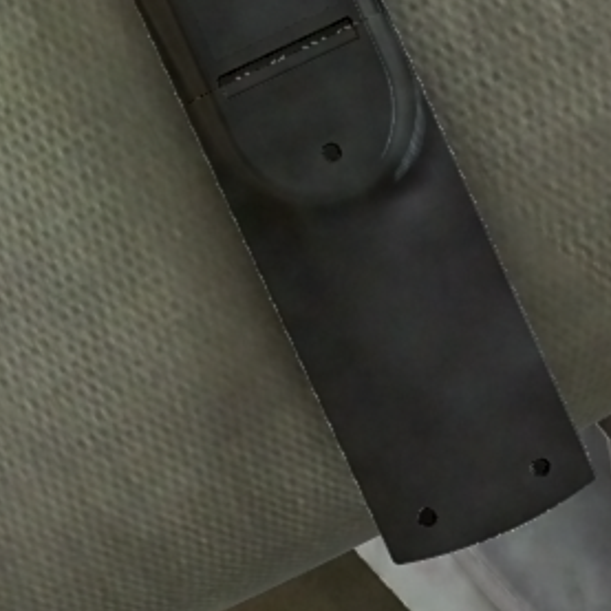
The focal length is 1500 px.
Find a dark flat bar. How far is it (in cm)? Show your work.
Pixel: (342, 274)
Edge pixels: (213, 176), (419, 81)
Apparent size = √((419 − 213)² + (176 − 81)²) = 227 px
Actual size ≈ 4.9 cm
Distance = focal length × actual size ÷ apparent size = 1500 × 4.9 ÷ 227 = 32.4 cm
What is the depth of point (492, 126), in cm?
33.9
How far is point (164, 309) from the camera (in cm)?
34.6
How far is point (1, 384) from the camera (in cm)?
35.0
